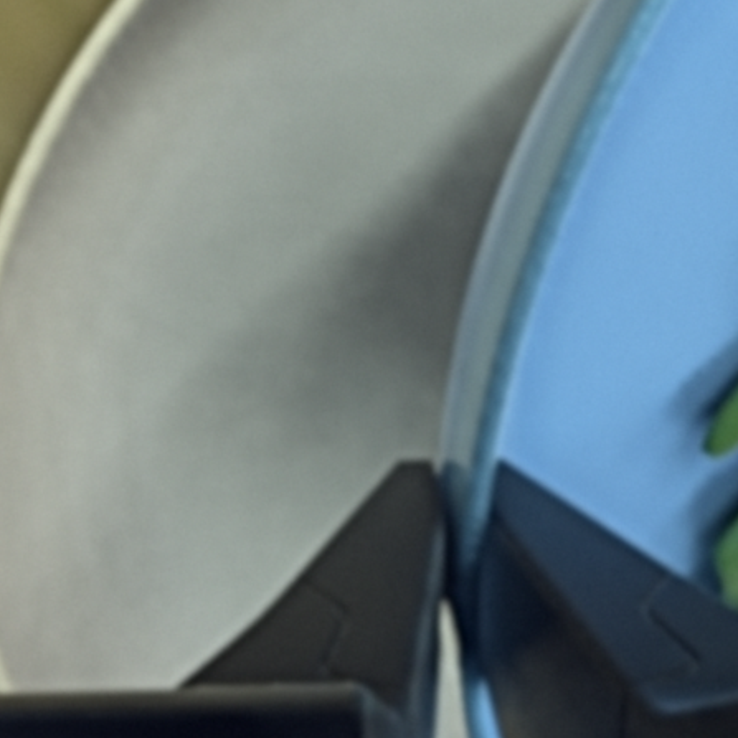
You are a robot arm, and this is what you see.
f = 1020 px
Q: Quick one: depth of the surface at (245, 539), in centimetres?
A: 18.3 centimetres, roughly.
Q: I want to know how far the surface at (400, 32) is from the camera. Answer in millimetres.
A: Around 163 millimetres.
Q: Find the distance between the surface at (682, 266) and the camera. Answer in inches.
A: 5.3 inches.
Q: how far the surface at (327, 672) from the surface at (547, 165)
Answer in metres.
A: It comes to 0.047 metres.
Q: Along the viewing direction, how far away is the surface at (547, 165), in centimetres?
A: The surface at (547, 165) sits about 8.7 centimetres away.
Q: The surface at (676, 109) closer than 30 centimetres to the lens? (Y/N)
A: Y
